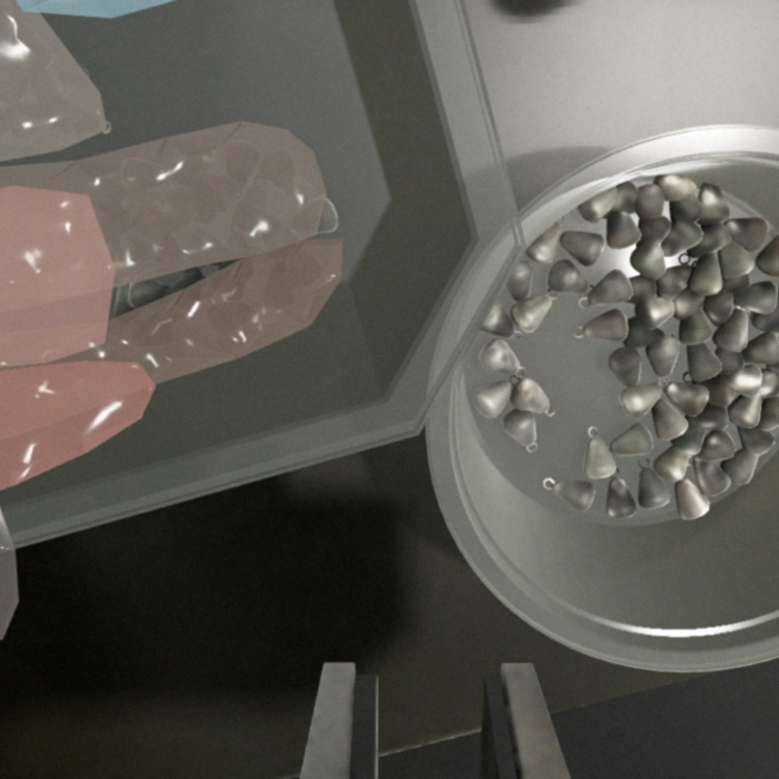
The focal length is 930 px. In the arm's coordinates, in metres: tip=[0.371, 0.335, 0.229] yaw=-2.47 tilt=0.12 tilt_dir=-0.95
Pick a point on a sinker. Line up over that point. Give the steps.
Sinker: pixel (520, 419)
Where the gripper would land: (404, 433)
Error right in the image ≈ 0.031 m
Error up in the image ≈ 0.007 m
Image right, in the arm's axes = (cos(yaw), sin(yaw)) = (cos(-2.47), sin(-2.47)) = (-0.783, -0.622)
Image up, in the arm's axes = (-sin(yaw), cos(yaw)) = (0.622, -0.783)
Move = error right × image right + error up × image up = 0.031 × (-0.783, -0.622) + 0.007 × (0.622, -0.783) = (-0.020, -0.025) m
Goal = tip + move = (0.371, 0.335) + (-0.020, -0.025) = (0.351, 0.310) m
Length of the move = √((-0.020)² + (-0.025)²) = 0.032 m
Lined up to begin with (within 0.02 m)? 0.032 ≥ 0.02, so no
